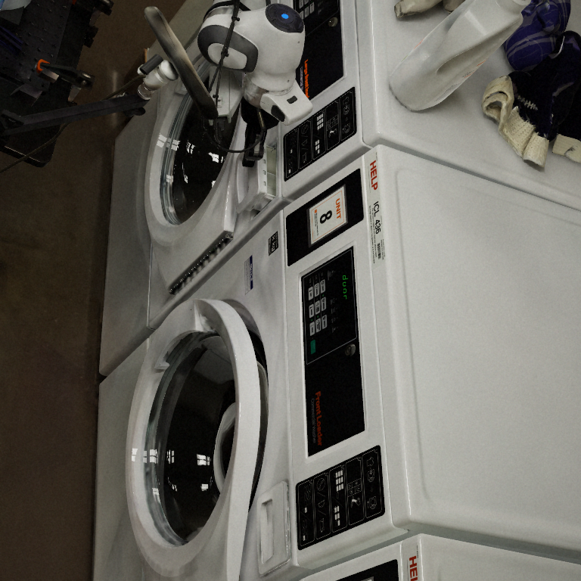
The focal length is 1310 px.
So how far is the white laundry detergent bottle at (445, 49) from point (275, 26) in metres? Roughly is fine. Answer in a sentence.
They're about 0.3 m apart.
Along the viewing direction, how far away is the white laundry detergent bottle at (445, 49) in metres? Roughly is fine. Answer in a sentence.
It's roughly 2.2 m from the lens.
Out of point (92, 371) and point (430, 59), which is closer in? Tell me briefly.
Point (430, 59), it seems.
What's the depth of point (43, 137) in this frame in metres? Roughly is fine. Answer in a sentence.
I'd estimate 2.4 m.
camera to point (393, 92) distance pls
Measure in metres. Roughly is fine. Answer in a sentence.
The camera is 2.3 m from point (393, 92).
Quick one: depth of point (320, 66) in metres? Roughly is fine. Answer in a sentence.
It's about 2.5 m away.
